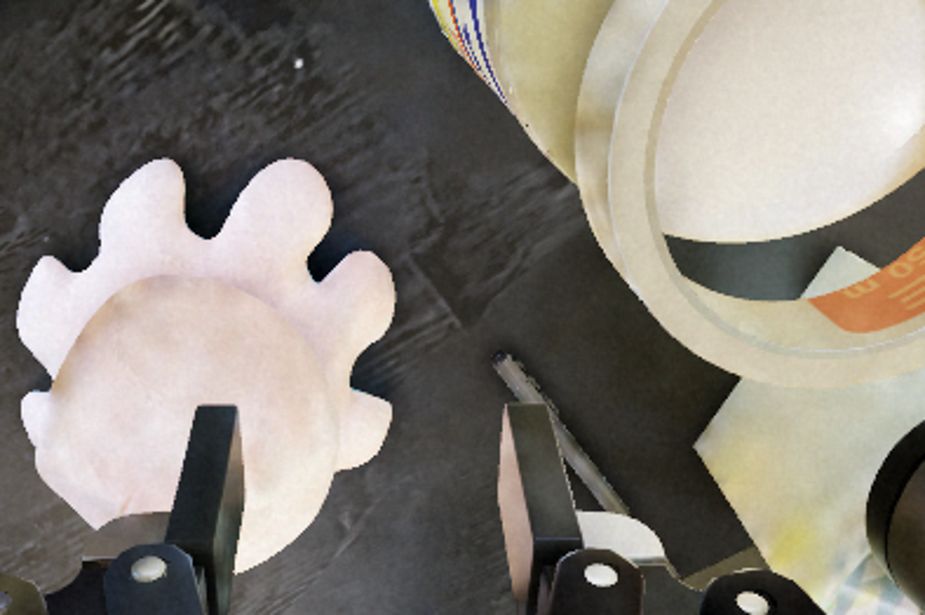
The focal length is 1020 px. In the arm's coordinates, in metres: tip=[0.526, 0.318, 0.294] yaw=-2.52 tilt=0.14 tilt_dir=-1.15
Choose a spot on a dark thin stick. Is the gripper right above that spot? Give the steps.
Dark thin stick: pixel (576, 456)
Where the gripper would land: (350, 143)
Gap right in the picture ≈ 0.103 m
Gap up in the picture ≈ -0.143 m
Picture right, in the arm's axes = (cos(yaw), sin(yaw)) = (cos(-2.52), sin(-2.52)) = (-0.813, -0.582)
Picture up, in the arm's axes = (-sin(yaw), cos(yaw)) = (0.582, -0.813)
Move = gap right × picture right + gap up × picture up = 0.103 × (-0.813, -0.582) + (-0.143) × (0.582, -0.813) = (-0.167, 0.056) m
Target = tip + move = (0.526, 0.318) + (-0.167, 0.056) = (0.359, 0.374) m
Length of the move = √((-0.167)² + 0.056²) = 0.176 m
Lined up (within 0.02 m)? 0.176 ≥ 0.02, so no
